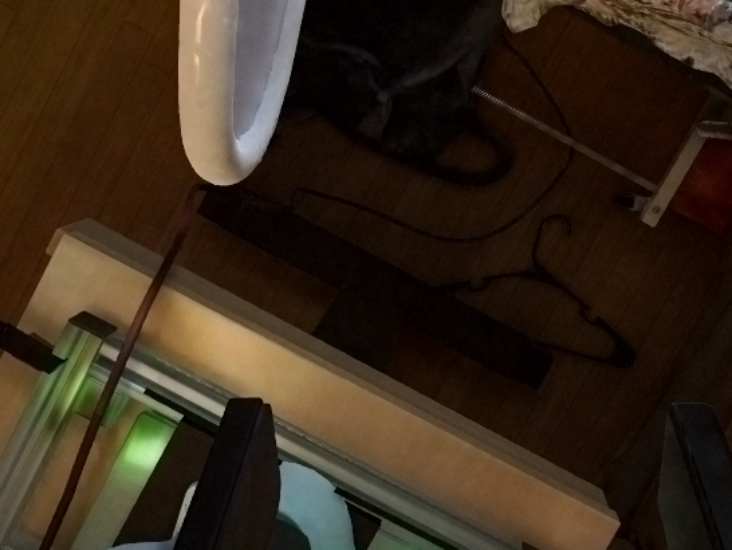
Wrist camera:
The camera's distance to the spot at [621, 7] comes out to seven hundred fifty-six millimetres.
Seen from the camera, the spot at [217, 38] lies at a depth of one hundred seven millimetres.
As for the spot at [282, 392] and the spot at [494, 171], the farther away is the spot at [494, 171].
The 3D distance between the spot at [232, 542] and the spot at [217, 38] comes to sixty-seven millimetres.
